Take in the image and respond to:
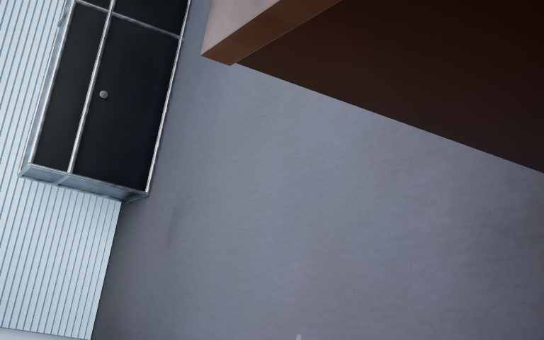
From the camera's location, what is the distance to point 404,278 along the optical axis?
1.180 meters

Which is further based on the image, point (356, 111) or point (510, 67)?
point (356, 111)

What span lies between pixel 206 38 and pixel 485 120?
22.4cm

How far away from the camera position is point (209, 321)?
1.911m

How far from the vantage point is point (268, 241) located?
170.5 cm

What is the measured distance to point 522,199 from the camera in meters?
0.984

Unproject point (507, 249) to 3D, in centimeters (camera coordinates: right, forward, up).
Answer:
(35.4, 98.5, -12.0)

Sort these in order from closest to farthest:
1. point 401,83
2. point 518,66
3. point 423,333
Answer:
point 518,66 < point 401,83 < point 423,333

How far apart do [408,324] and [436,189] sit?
24.1 cm

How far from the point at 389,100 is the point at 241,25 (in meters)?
0.149

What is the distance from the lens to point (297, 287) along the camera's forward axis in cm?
150.9

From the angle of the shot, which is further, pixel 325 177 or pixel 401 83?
pixel 325 177

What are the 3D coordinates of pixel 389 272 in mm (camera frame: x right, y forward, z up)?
(219, 1224, -191)

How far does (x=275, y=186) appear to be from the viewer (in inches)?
68.79

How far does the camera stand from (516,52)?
38.3 cm

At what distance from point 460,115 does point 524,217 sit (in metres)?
0.527

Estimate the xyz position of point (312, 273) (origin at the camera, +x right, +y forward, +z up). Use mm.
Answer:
(91, 1466, -232)

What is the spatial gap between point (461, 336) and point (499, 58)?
725 mm

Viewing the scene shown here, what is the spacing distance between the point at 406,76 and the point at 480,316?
0.658m

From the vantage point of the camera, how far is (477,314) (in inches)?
39.60

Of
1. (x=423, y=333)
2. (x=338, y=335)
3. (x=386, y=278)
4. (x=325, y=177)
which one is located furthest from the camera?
(x=325, y=177)

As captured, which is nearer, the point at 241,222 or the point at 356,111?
the point at 356,111

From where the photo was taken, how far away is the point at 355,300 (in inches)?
51.04
